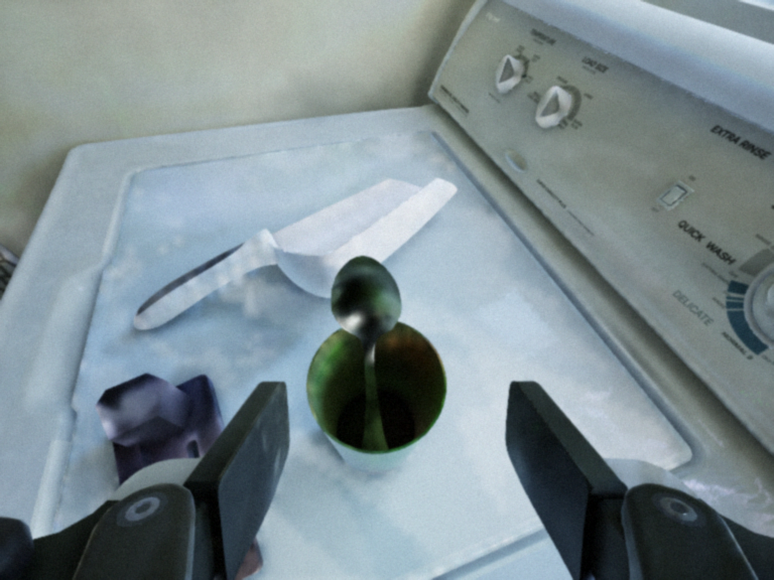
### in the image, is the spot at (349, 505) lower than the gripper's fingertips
Yes.

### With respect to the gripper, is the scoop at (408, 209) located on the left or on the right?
Right.

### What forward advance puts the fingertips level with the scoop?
227 mm.

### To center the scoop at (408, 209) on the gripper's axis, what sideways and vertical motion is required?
Right by 17 mm and up by 57 mm.

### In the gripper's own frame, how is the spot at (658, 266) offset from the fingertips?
Right by 228 mm, up by 10 mm and forward by 198 mm.

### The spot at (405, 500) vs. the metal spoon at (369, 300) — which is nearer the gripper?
The metal spoon.

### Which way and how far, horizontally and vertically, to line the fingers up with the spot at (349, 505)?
Left by 27 mm and down by 132 mm.

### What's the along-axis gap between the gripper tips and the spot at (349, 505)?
97 mm.

